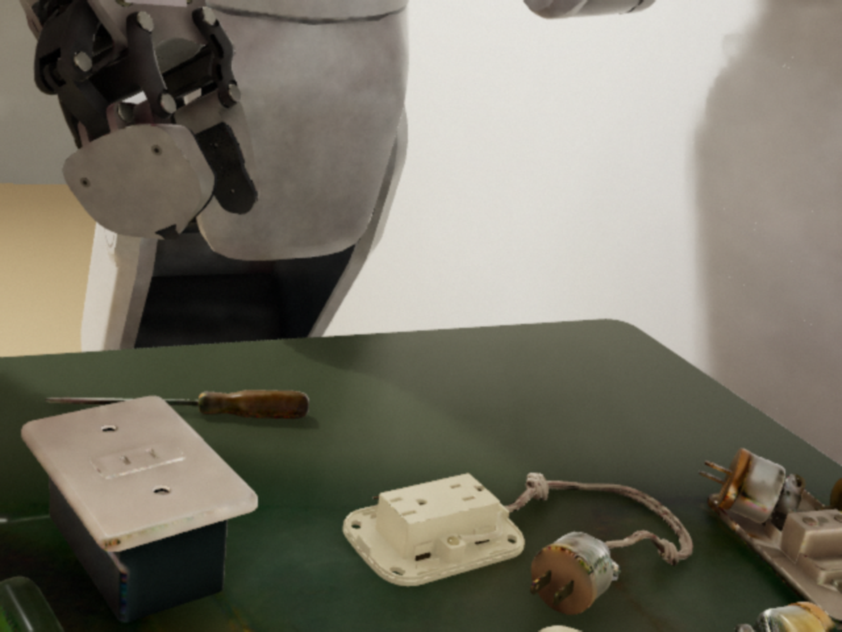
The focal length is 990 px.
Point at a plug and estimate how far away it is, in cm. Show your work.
Location: (582, 581)
Edge pixels: (542, 600), (601, 541)
Apparent size = √((601 - 542)² + (600 - 541)²) = 83 px
True size ≈ 4.2 cm
Depth = focal length · true size / apparent size = 990 · 4.2 / 83 = 50.1 cm
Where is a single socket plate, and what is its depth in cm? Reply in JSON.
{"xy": [161, 477], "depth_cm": 46.0}
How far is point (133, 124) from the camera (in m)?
0.388
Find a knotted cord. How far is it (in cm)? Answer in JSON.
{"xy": [537, 481], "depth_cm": 58.0}
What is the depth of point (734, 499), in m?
0.571
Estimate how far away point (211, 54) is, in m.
0.427
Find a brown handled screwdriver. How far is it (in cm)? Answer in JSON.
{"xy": [266, 404], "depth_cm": 62.4}
